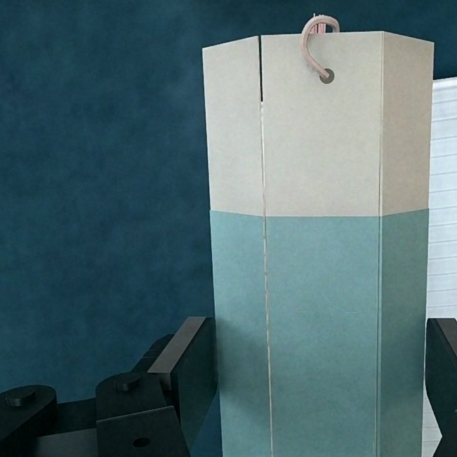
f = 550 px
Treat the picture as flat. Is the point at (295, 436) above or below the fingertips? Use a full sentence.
The point at (295, 436) appears below the fingertips in the picture.
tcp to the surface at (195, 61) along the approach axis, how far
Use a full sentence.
The remaining forward travel before the fingers are even with the surface at (195, 61) is 12.7 centimetres.
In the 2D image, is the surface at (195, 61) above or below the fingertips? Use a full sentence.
The surface at (195, 61) appears above the fingertips in the 2D image.
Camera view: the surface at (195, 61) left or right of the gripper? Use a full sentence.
Compared with the jaws, the surface at (195, 61) is off to the left.
